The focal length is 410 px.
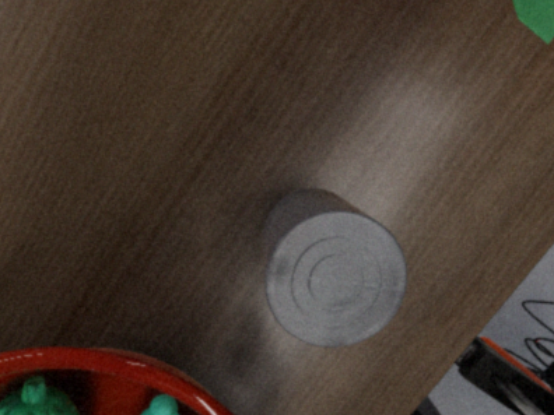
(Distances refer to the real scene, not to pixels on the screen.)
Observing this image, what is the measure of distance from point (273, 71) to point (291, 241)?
0.271 ft

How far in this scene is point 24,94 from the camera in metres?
0.165

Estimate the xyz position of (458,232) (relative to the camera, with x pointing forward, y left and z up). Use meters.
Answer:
(0.186, -0.079, -0.011)

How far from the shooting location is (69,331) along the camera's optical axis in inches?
7.17

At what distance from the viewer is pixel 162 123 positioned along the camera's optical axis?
0.560ft

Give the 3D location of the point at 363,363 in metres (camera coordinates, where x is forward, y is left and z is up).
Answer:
(0.194, -0.040, -0.074)

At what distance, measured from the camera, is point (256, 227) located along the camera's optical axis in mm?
180

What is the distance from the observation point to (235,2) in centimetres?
16.6

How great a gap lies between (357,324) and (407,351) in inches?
3.32

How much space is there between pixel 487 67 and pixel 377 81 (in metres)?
0.045

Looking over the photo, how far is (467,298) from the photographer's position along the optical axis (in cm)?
19.2

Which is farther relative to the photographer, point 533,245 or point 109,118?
point 533,245

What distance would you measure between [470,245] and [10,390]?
0.211 metres

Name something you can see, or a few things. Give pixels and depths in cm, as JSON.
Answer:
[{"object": "grey cylinder", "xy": [337, 257], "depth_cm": 12.2}]

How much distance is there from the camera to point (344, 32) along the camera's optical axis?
0.558ft

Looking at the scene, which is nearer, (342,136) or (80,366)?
(80,366)

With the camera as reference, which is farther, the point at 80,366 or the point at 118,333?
the point at 118,333

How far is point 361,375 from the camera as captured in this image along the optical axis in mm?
195
